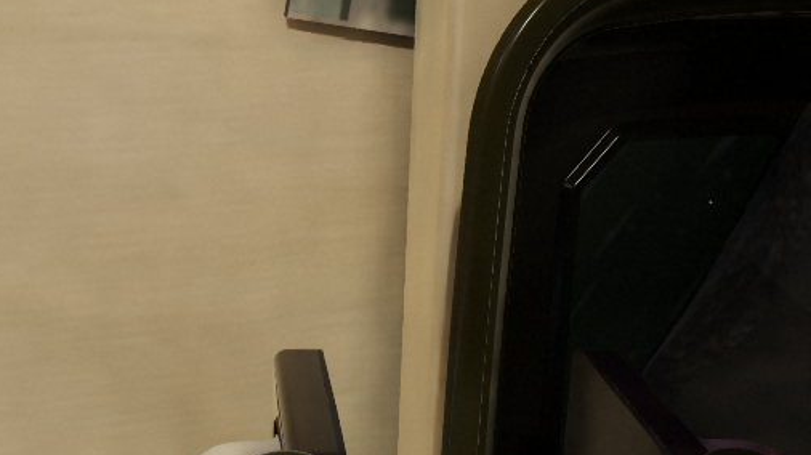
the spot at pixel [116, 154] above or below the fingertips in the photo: Above
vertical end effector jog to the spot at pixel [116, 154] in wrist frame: Up: 0.024 metres
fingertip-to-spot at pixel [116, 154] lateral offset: Left: 0.060 metres
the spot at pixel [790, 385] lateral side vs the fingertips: Right
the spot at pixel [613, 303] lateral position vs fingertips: Right: 0.049 metres
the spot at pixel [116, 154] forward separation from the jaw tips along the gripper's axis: 0.077 metres
